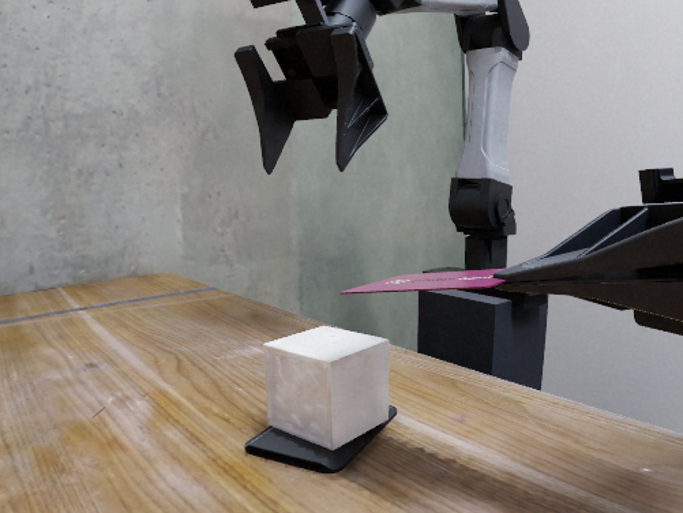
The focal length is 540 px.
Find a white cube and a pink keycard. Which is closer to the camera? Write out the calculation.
White cube: pixel (308, 382), depth ≈ 29.8 cm
Pink keycard: pixel (432, 283), depth ≈ 25.3 cm
Depths: 25.3 < 29.8
Closer: pink keycard
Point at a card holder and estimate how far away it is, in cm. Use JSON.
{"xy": [311, 457], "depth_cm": 28.8}
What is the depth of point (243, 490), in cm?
26.7
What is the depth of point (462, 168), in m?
0.739
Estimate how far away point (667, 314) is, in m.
0.193
